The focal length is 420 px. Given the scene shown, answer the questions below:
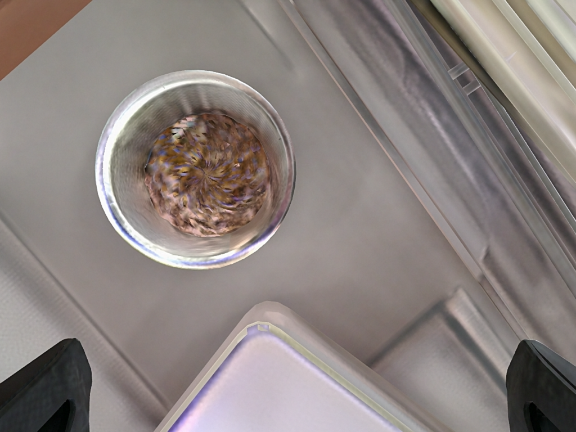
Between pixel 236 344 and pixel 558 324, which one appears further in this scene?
pixel 558 324

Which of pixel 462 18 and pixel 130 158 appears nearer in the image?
pixel 462 18

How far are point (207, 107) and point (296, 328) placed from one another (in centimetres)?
11.0

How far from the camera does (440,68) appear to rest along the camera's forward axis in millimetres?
167

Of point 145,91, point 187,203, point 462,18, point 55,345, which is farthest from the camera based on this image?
point 187,203

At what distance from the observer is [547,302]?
220 millimetres

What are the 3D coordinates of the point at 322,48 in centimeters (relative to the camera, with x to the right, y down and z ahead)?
(1.7, -8.1, 20.4)

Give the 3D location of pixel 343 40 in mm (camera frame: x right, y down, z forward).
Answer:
(28, -88, 210)

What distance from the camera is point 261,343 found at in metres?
0.17

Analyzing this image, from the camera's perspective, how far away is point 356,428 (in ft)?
0.58

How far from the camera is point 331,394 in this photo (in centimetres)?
17.5

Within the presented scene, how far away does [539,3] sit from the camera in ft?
0.38

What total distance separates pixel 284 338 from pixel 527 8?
0.15 meters

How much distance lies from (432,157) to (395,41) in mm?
61

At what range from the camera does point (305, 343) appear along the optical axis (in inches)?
7.29

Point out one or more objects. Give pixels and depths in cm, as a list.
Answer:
- brown topping [211, 157]: 20.0 cm
- small cup [150, 121]: 18.8 cm

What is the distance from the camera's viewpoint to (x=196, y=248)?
0.614 feet

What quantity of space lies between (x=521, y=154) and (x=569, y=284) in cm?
7.3
